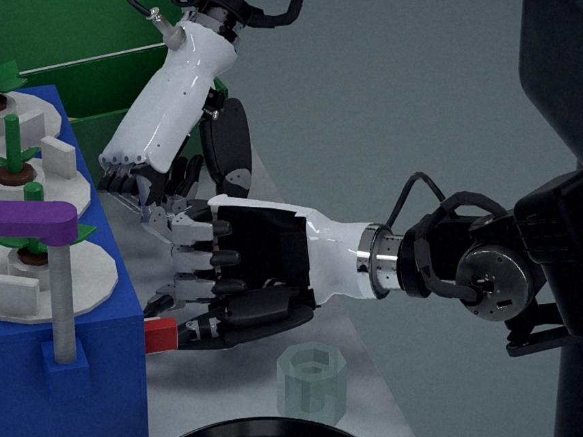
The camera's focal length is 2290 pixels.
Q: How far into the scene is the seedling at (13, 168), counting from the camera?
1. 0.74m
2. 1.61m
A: 2.
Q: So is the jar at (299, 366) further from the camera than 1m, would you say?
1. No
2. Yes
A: 2.
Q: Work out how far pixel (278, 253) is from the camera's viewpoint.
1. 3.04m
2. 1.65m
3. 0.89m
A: 2.
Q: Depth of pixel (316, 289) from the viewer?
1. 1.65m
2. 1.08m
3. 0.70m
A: 1.
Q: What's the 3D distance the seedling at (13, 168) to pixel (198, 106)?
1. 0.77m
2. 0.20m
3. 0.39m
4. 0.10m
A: 2.
